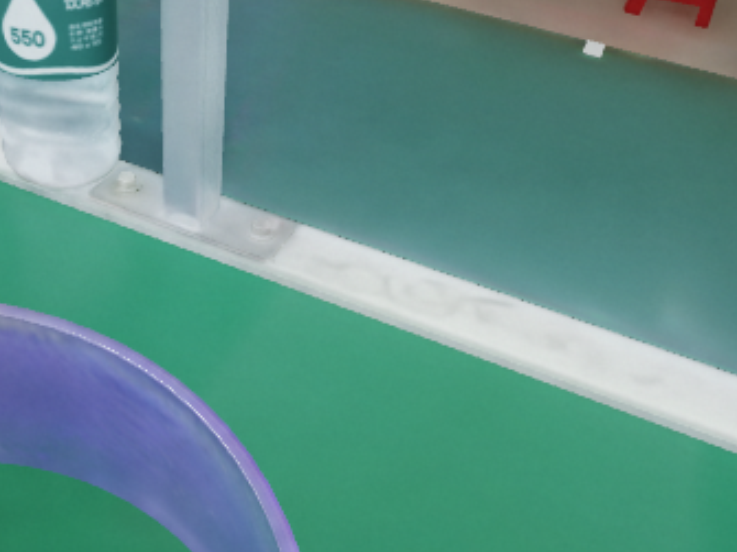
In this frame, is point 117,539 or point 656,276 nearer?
point 117,539

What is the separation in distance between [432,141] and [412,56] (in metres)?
0.145

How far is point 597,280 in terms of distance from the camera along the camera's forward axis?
423 millimetres

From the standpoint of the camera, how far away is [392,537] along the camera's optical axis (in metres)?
0.281

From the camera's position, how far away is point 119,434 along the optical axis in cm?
13.3

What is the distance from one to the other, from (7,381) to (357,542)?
0.575 feet

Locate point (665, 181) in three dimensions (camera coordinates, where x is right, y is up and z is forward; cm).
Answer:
(19.5, 6.3, 52.7)

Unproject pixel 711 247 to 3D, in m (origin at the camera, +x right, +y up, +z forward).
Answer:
(0.199, 0.017, 0.470)

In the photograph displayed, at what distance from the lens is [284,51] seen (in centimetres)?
59.9

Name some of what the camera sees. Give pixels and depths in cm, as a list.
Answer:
- water bottle [71,29]: 34.8 cm

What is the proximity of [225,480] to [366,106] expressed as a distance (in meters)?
0.457

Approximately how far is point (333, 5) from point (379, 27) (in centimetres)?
5.8

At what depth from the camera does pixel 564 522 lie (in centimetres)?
30.1

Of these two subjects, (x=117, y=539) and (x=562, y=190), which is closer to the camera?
(x=117, y=539)

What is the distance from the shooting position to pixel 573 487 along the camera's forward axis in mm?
315

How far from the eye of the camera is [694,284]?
1.430 feet

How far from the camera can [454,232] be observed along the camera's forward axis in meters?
0.437

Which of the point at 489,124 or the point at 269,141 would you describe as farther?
the point at 489,124
